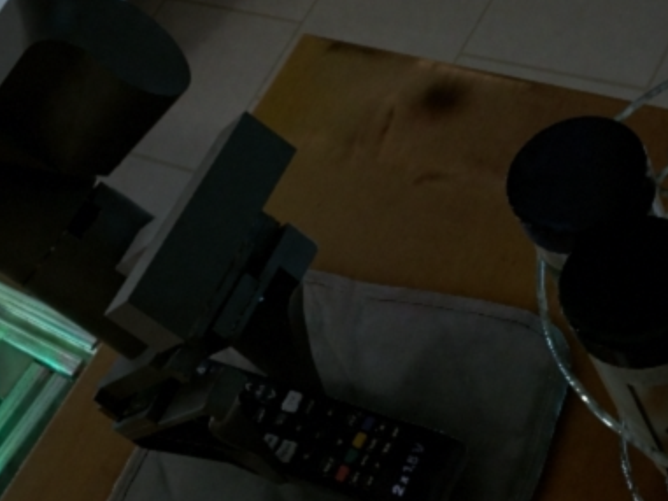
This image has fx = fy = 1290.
How far does the spot at pixel (x=242, y=72) lie from the point of view of this shot? A rough figure will do. Answer in a sentence.
The depth is 214 centimeters.
How far is the spot at pixel (x=463, y=172) from me, looking through this camera? A rough figure will do. Answer in a sentence.
Its depth is about 72 centimeters.
Is the spot at pixel (x=479, y=461) more than 100 centimeters from where the picture was taken?
nope
Say the depth of the spot at pixel (x=135, y=56). A rough figure will do. Tell me briefly.
49 centimeters, roughly.
Tell me how far into the scene the spot at pixel (x=32, y=0) sits, measured from the camera. A rough figure will do. Answer in a sentence.
It's about 47 centimeters away.
How far is the spot at pixel (x=248, y=160) from me, looking through this camera? A rough figure will do. Answer in a sentence.
It's about 48 centimeters away.
